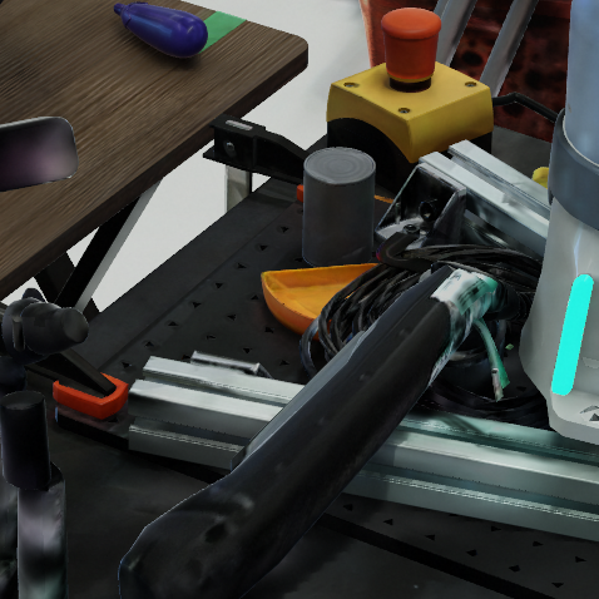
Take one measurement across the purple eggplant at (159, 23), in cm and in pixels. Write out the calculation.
Physical span ≈ 2.8 cm
Opposite edges: (154, 47), (164, 7)
Span in pixels = √((164 - 154)² + (47 - 7)²) = 41 px
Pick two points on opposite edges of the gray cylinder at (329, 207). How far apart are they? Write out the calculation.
Physical span ≈ 4.2 cm
Opposite edges: (303, 207), (374, 208)
Span in pixels = √((374 - 303)² + (208 - 207)²) = 71 px
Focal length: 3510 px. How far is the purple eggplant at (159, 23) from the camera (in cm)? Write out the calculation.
Depth = focal length × physical span / span in pixels = 3510 × 2.8 / 41 = 239.7 cm
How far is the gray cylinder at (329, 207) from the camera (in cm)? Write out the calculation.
Depth = focal length × physical span / span in pixels = 3510 × 4.2 / 71 = 207.6 cm
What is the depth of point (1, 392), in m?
1.68
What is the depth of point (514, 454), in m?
1.87
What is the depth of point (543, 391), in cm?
188.1
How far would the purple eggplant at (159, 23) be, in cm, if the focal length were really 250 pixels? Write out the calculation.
Depth = focal length × physical span / span in pixels = 250 × 2.8 / 41 = 17.1 cm
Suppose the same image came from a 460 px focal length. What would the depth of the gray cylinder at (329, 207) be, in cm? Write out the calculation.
Depth = focal length × physical span / span in pixels = 460 × 4.2 / 71 = 27.2 cm
